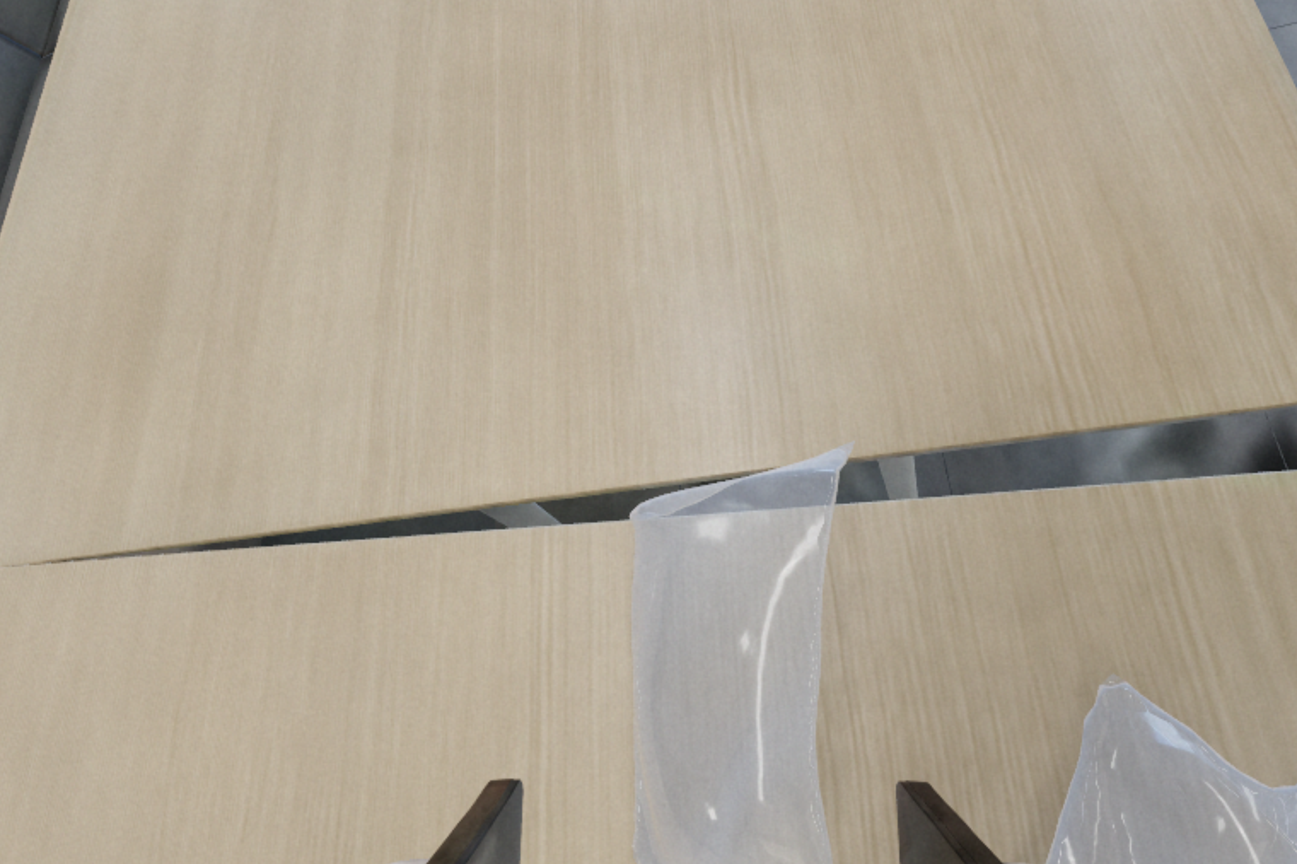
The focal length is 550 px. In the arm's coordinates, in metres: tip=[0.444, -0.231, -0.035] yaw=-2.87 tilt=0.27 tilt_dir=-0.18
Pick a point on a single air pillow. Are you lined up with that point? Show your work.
Single air pillow: at (722, 846)
Going straight down, the gripper lands at: (734, 746)
Error right in the picture ≈ -0.004 m
Error up in the picture ≈ -0.030 m
Picture right, in the arm's axes = (cos(yaw), sin(yaw)) = (cos(-2.87), sin(-2.87)) = (-0.963, -0.268)
Picture up, in the arm's axes = (-sin(yaw), cos(yaw)) = (0.268, -0.963)
Move = error right · picture right + error up · picture up = -0.004 · (-0.963, -0.268) + (-0.030) · (0.268, -0.963) = (-0.004, 0.030) m
Goal = tip + move = (0.444, -0.231) + (-0.004, 0.030) = (0.440, -0.201) m
Distance to move = √((-0.004)² + 0.030²) = 0.030 m
Lined up (within 0.02 m)? 0.030 ≥ 0.02, so no
